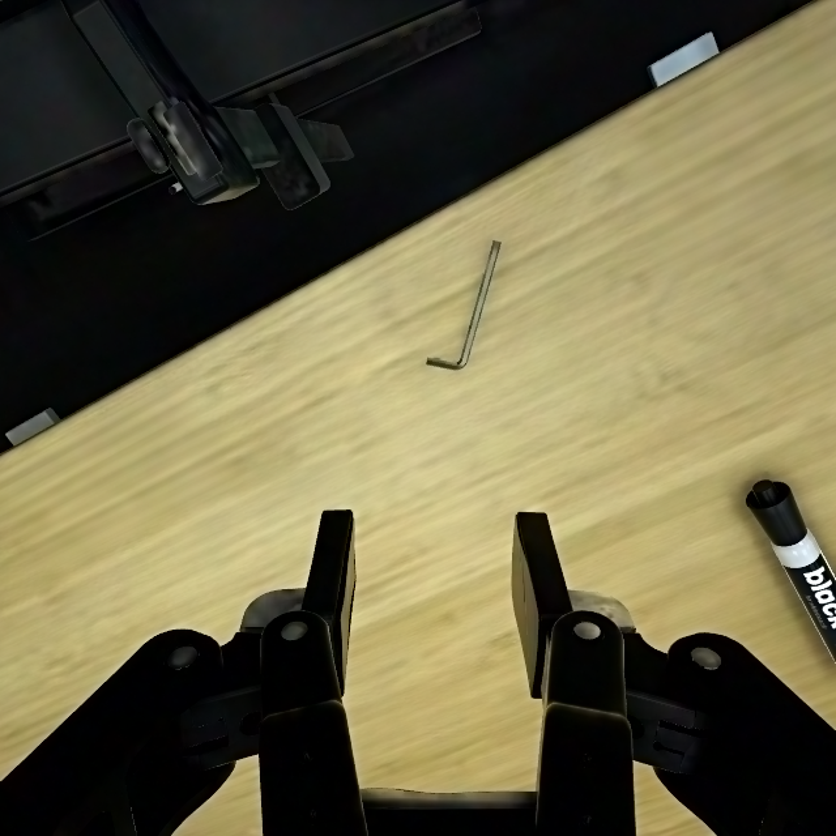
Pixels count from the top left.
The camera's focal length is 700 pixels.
horizontal and vertical end effector correction for the black marker at pixel (810, 585): Right by 169 millimetres and down by 99 millimetres
jaw tips to the black marker at pixel (810, 585) forward along the gripper's axis: 107 millimetres
point (382, 329) distance (gripper tips): 141 millimetres
forward gripper travel left to the hex key: 135 millimetres
point (448, 683) relative to gripper: Right by 12 millimetres, down by 175 millimetres and forward by 124 millimetres
approach-axis distance from the fingertips to point (753, 529): 126 millimetres
